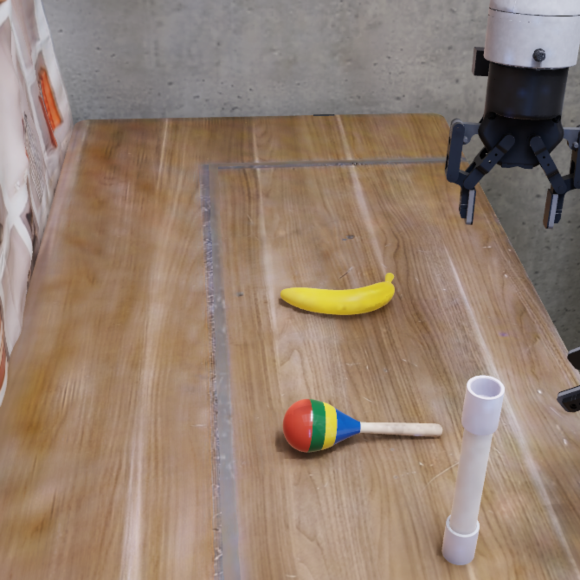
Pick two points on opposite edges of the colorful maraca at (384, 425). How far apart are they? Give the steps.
True size ≈ 19.1 cm
Edge pixels: (283, 425), (440, 425)
Apparent size = 440 - 283 = 157 px
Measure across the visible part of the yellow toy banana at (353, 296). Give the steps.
True size ≈ 14.5 cm
Edge pixels: (294, 305), (394, 290)
Apparent size = sqrt((394 - 294)^2 + (305 - 290)^2) = 101 px
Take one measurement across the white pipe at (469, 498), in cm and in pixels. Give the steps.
True size ≈ 2.6 cm
Edge pixels: (453, 495), (480, 500)
Apparent size = sqrt((480 - 453)^2 + (500 - 495)^2) = 27 px
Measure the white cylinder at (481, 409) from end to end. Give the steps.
True size ≈ 5.5 cm
Edge pixels: (477, 435), (487, 375)
Apparent size = sqrt((487 - 477)^2 + (435 - 375)^2) = 61 px
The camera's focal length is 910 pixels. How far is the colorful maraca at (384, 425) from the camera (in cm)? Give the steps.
Distance = focal length * true size / apparent size = 910 * 19.1 / 157 = 110.7 cm
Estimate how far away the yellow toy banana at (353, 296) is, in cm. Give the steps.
Distance = focal length * true size / apparent size = 910 * 14.5 / 101 = 130.6 cm
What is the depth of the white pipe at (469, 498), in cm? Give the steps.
Distance = focal length * true size / apparent size = 910 * 2.6 / 27 = 87.6 cm
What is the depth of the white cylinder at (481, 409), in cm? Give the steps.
Distance = focal length * true size / apparent size = 910 * 5.5 / 61 = 82.0 cm
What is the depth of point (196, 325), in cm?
125.8
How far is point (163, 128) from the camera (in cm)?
178.5
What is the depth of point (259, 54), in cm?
177.4
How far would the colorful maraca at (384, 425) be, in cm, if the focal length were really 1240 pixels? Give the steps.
Distance = focal length * true size / apparent size = 1240 * 19.1 / 157 = 150.9 cm
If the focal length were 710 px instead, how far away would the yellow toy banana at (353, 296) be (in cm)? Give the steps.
Distance = focal length * true size / apparent size = 710 * 14.5 / 101 = 101.9 cm
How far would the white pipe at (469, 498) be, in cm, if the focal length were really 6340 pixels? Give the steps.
Distance = focal length * true size / apparent size = 6340 * 2.6 / 27 = 610.5 cm
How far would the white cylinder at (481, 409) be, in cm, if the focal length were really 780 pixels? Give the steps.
Distance = focal length * true size / apparent size = 780 * 5.5 / 61 = 70.3 cm
